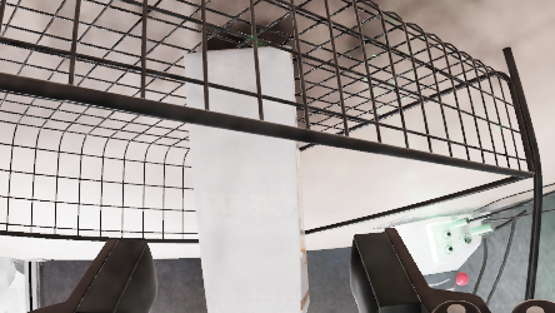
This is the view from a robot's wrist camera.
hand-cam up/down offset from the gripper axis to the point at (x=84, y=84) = Up: 5.4 centimeters
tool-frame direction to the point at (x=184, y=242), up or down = Down
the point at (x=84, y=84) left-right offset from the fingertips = Left: 8.1 centimeters
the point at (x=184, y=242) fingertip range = 10.8 centimeters
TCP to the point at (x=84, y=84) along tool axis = 5.5 centimeters
